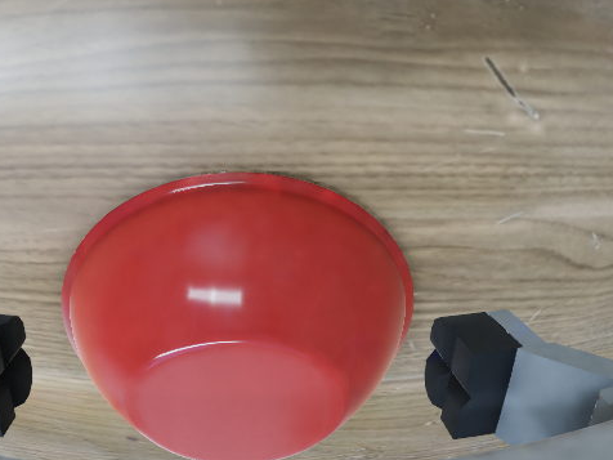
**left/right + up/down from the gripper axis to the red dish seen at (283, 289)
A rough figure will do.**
right by 0.02 m, then down by 0.02 m

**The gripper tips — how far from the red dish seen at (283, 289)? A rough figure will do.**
0.08 m

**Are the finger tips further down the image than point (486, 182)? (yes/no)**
yes

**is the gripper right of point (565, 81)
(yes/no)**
no

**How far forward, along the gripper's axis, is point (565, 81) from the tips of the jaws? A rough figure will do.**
0.09 m

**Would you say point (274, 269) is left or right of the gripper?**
right

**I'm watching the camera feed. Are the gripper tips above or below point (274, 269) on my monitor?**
below

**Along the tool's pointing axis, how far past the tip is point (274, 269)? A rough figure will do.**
0.08 m

